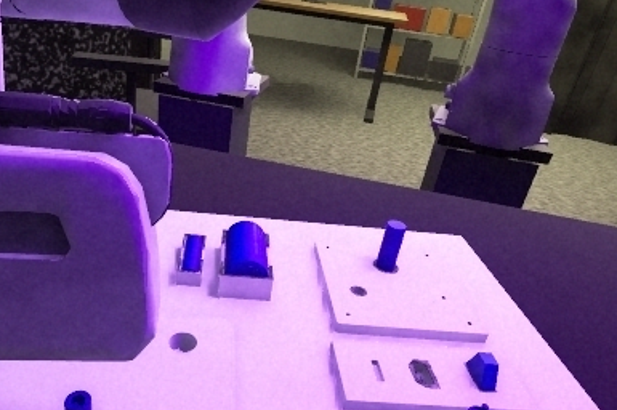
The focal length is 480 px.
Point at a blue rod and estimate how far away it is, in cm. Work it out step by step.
Pixel: (398, 233)
Edge pixels: (383, 270), (397, 221)
Span in pixels = sqrt((397 - 383)^2 + (270 - 221)^2) = 51 px
True span: about 4.3 cm
Distance from the camera = focal length * true span / span in pixels = 480 * 4.3 / 51 = 40.5 cm
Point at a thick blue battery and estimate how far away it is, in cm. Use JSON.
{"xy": [241, 253], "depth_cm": 35.1}
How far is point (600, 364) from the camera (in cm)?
34.8
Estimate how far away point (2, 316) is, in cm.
16.1
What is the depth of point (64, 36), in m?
1.43
